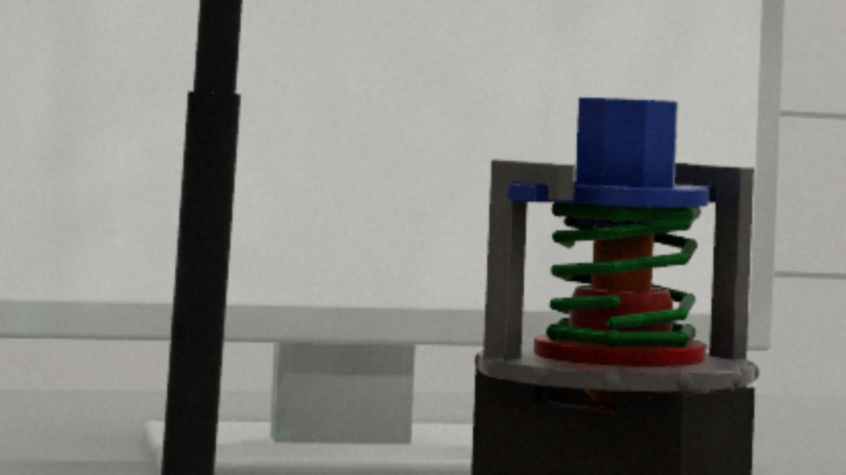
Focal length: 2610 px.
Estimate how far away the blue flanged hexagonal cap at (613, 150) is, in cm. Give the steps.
Real size ≈ 2.5 cm
Edges: (611, 205), (615, 98)
Size in pixels = √((615 − 611)² + (205 − 98)²) = 107 px
Distance from the camera = focal length × real size ÷ size in pixels = 2610 × 2.5 ÷ 107 = 61.0 cm
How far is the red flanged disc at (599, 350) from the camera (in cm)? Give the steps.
Real size ≈ 3.9 cm
Edges: (534, 349), (704, 353)
Size in pixels = √((704 − 534)² + (353 − 349)²) = 170 px
Distance from the camera = focal length × real size ÷ size in pixels = 2610 × 3.9 ÷ 170 = 59.9 cm
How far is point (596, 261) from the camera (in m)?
0.593
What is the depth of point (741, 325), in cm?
61.3
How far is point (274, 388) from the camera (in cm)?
152.6
